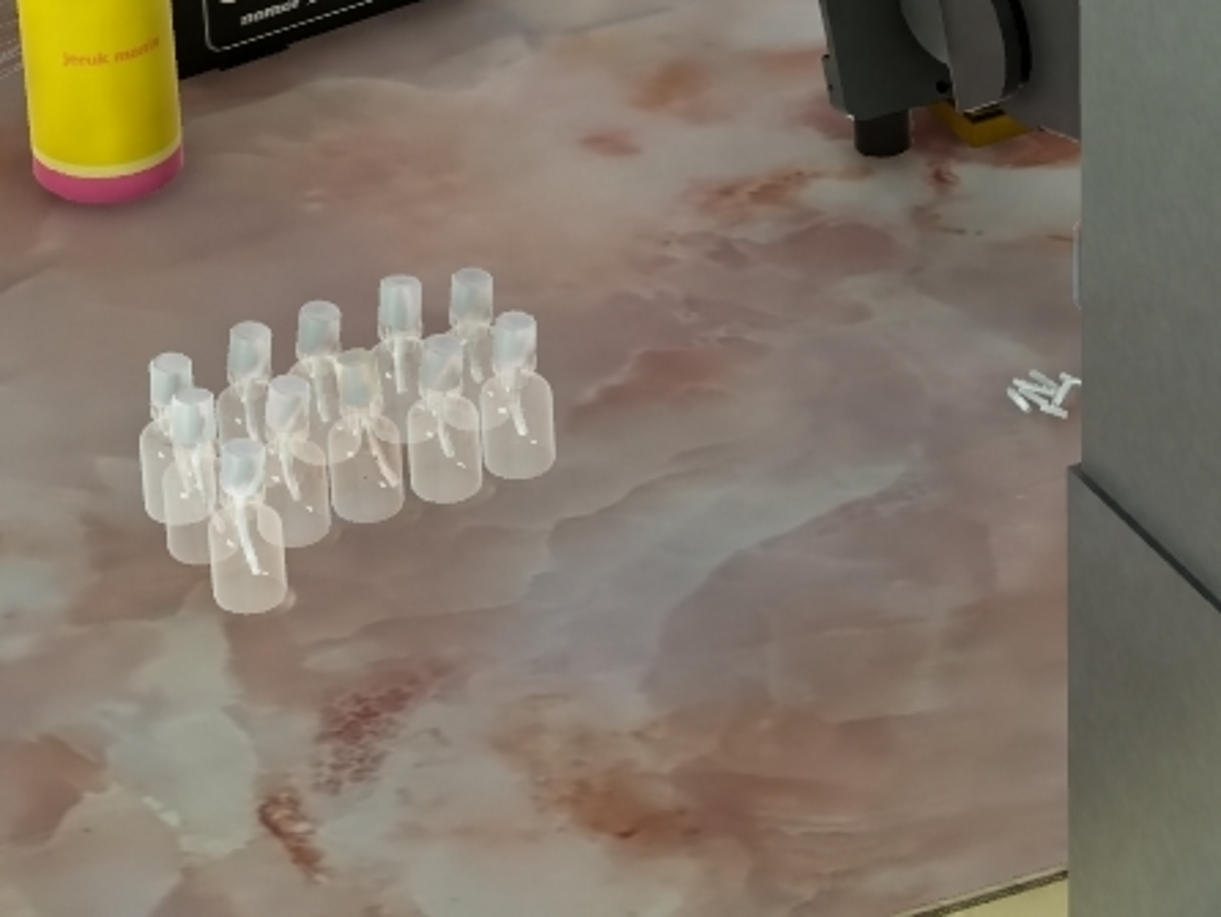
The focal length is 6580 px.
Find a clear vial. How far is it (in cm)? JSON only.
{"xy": [521, 409], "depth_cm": 189.0}
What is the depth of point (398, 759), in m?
1.786
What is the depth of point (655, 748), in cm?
178.4
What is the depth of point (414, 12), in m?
2.149
